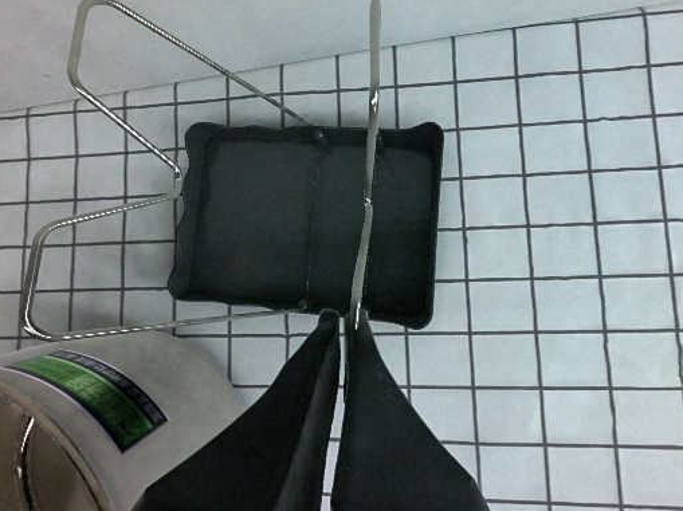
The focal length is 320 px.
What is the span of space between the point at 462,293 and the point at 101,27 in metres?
0.311

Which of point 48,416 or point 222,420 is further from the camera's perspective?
point 222,420

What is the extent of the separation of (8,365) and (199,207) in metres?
0.142

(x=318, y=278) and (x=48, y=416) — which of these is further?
(x=318, y=278)

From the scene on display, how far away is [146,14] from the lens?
213 millimetres

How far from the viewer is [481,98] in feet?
0.778

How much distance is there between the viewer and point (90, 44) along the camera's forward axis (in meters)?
0.240

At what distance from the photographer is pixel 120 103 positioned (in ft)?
0.975

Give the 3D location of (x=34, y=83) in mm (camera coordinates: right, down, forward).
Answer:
(-249, -143, 284)

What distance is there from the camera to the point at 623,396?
217mm

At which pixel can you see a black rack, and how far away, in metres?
(328, 216), 0.257 metres

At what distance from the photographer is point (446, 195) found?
243mm

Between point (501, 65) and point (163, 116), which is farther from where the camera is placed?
point (163, 116)

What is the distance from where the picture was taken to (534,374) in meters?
0.229

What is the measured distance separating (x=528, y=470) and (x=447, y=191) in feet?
0.689

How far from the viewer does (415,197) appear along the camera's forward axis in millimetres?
242

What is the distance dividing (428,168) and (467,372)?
0.156m

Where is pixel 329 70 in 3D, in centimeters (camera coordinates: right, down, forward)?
(-0.8, -15.4, 25.9)
